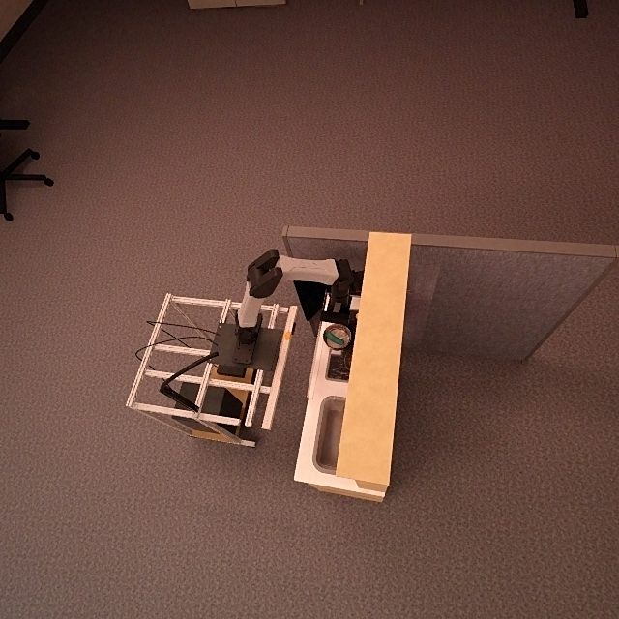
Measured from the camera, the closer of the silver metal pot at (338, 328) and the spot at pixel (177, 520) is the silver metal pot at (338, 328).
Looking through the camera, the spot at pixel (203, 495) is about 1.93 m away.
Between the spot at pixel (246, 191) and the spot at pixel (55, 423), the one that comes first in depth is the spot at pixel (55, 423).
